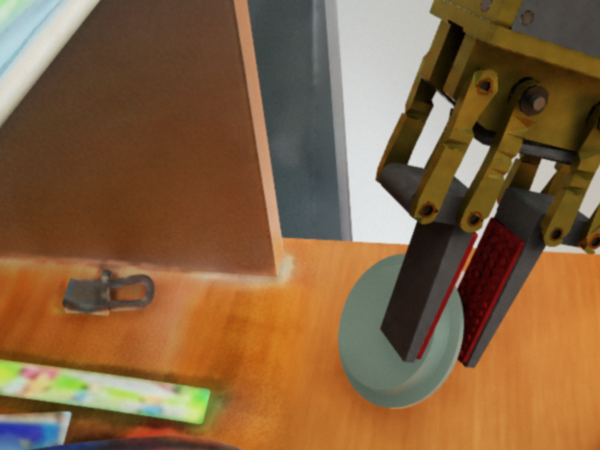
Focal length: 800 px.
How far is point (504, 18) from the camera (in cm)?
24.1
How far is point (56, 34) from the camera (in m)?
0.186
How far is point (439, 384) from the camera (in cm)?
31.8
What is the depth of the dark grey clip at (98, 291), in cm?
43.6
